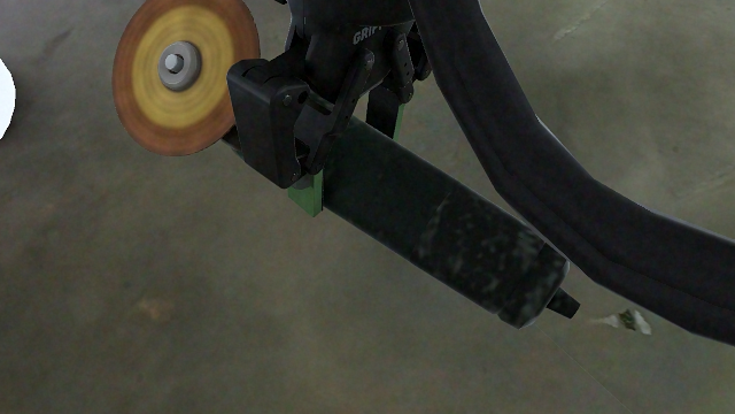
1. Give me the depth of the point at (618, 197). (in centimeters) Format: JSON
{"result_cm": 12.0}
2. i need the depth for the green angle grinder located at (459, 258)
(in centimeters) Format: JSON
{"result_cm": 23.9}
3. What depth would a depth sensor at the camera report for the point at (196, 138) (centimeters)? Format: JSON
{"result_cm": 26.9}
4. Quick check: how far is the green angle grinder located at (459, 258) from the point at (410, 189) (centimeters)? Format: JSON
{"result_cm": 4.5}
